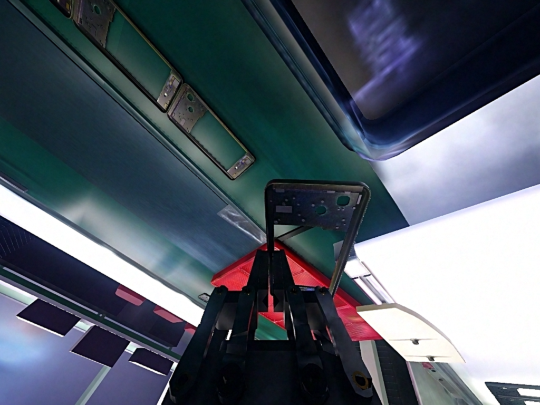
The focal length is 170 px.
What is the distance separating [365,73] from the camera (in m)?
0.068

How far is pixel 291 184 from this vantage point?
12.8 cm

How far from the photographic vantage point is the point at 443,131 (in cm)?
23.4

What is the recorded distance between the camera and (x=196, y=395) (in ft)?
0.226

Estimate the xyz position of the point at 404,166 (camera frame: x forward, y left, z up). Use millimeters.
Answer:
(270, -214, 58)

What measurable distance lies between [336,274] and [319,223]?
7.7 cm

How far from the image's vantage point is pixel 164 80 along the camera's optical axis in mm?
288

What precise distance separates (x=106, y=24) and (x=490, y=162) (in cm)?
60.4

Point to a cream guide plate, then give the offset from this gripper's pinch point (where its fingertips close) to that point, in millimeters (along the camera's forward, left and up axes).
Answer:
(409, 340), offset (157, -277, -213)

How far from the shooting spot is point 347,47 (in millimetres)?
65

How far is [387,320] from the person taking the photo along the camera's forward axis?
12.29 inches

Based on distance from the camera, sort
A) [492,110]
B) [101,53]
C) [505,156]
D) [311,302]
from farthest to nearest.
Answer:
[101,53]
[505,156]
[492,110]
[311,302]

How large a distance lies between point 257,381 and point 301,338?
0.026m

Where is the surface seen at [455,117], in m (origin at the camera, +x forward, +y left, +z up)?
(0.054, -0.059, 0.027)

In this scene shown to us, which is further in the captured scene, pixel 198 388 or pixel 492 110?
pixel 492 110

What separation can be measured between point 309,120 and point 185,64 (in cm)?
21.5

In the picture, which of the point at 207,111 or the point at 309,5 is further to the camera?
the point at 207,111

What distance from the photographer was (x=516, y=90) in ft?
0.647
